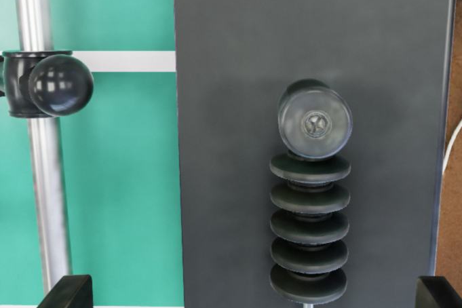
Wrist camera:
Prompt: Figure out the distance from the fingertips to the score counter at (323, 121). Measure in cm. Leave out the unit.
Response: 6.1

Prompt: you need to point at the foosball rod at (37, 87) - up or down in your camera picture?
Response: up

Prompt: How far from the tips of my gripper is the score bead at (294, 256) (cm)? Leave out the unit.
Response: 4.6

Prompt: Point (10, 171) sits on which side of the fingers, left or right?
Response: left

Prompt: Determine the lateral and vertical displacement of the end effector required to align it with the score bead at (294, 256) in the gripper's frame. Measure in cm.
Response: 1.5 right, 1.3 down

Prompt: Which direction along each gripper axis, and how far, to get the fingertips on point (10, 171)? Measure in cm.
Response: 17.6 left, 2.5 down, 19.1 forward

